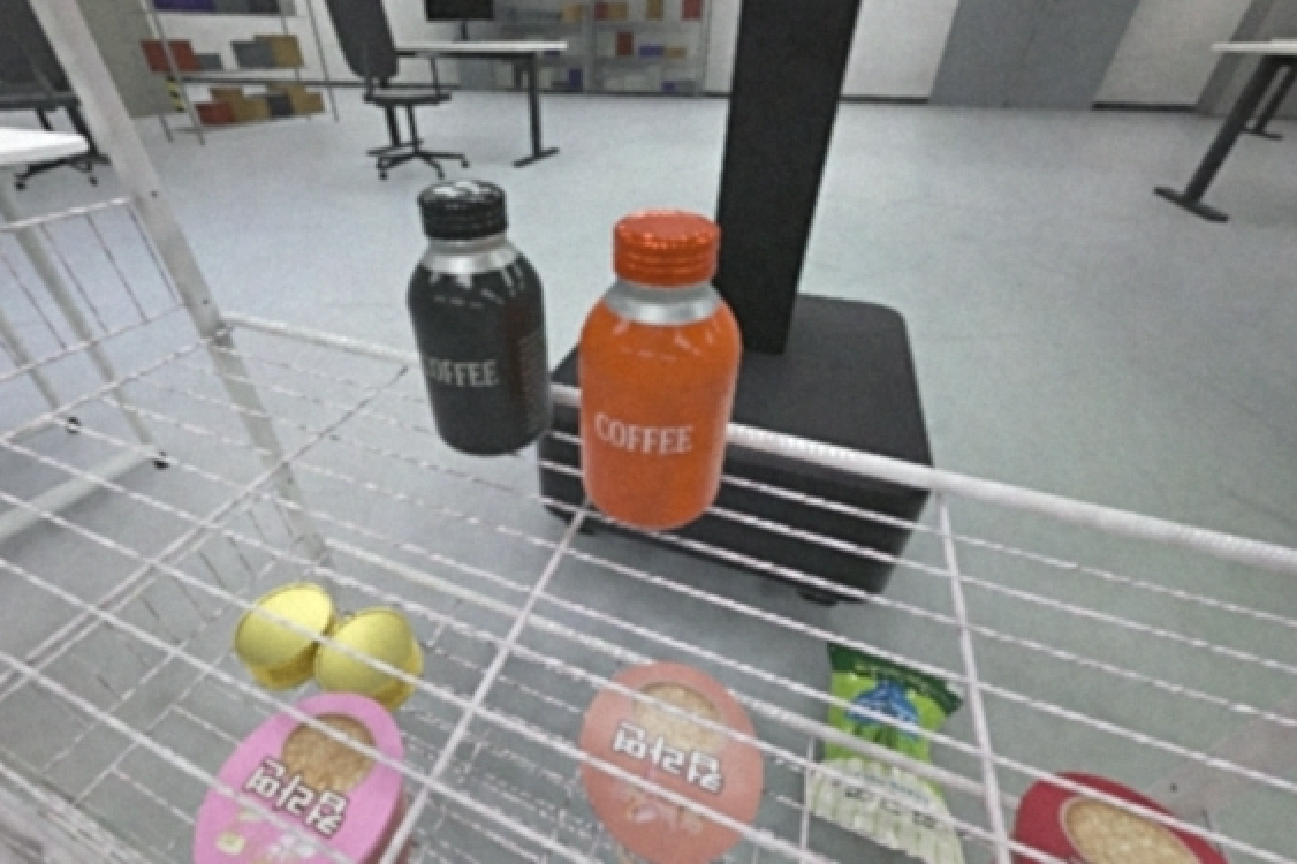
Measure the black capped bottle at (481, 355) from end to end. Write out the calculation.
Physical size ≈ 13.1 cm
Edge pixels: (460, 179), (494, 458)
Size in pixels = √((494 − 460)² + (458 − 179)²) = 281 px
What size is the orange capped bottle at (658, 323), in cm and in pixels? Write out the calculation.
Physical size ≈ 13.0 cm
Edge pixels: (658, 209), (658, 529)
Size in pixels = 529 − 209 = 320 px
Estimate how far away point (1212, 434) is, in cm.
125.3
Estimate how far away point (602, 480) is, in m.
0.231
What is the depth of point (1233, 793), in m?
0.280
